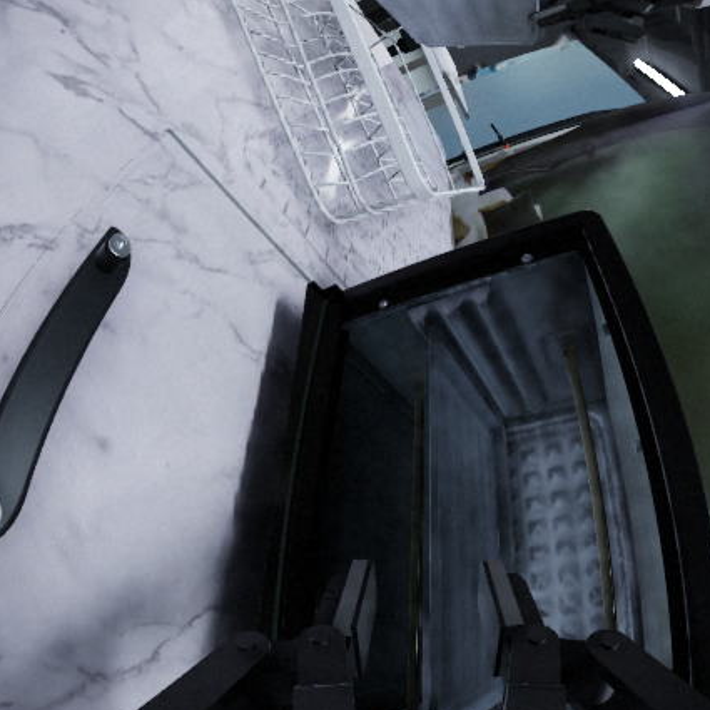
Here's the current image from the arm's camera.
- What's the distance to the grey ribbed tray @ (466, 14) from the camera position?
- About 27.9 cm from the camera.
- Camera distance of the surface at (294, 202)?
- Roughly 29.7 cm from the viewpoint.
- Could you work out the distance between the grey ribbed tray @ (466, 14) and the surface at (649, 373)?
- Around 37.0 cm, point to point.
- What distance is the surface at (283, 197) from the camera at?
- I'd say 28.5 cm.
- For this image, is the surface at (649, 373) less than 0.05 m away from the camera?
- No.
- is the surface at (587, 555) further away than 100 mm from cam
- Yes.
